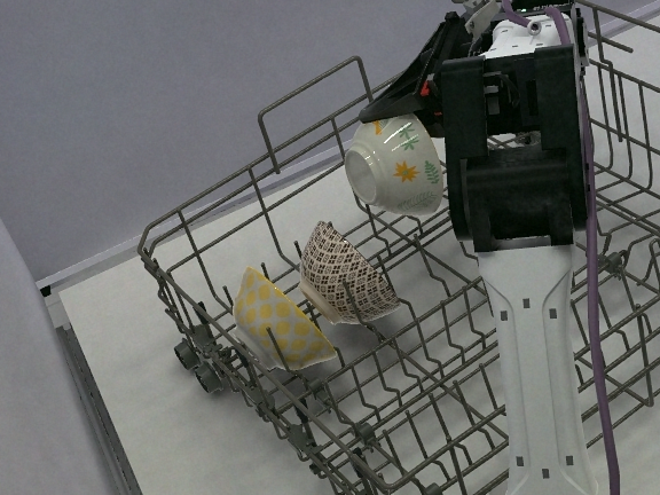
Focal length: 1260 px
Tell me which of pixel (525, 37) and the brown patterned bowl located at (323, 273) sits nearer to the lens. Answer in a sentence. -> Of the brown patterned bowl located at (323, 273) and pixel (525, 37), the one nearer the lens is pixel (525, 37).
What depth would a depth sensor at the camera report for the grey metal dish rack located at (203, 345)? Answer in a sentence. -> The distance between the lens and the grey metal dish rack located at (203, 345) is 1.24 metres.
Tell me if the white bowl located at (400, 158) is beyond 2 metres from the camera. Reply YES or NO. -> NO.
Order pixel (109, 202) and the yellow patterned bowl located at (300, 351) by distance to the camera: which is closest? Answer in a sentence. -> The nearer to the camera, of pixel (109, 202) and the yellow patterned bowl located at (300, 351), is the yellow patterned bowl located at (300, 351).
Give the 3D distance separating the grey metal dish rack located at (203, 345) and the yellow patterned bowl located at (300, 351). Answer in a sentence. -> The distance separating the grey metal dish rack located at (203, 345) and the yellow patterned bowl located at (300, 351) is roughly 0.11 metres.
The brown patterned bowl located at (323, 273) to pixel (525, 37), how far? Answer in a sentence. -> The distance of the brown patterned bowl located at (323, 273) from pixel (525, 37) is about 0.36 metres.
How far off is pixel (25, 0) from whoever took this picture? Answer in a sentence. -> Pixel (25, 0) is at a depth of 1.34 metres.
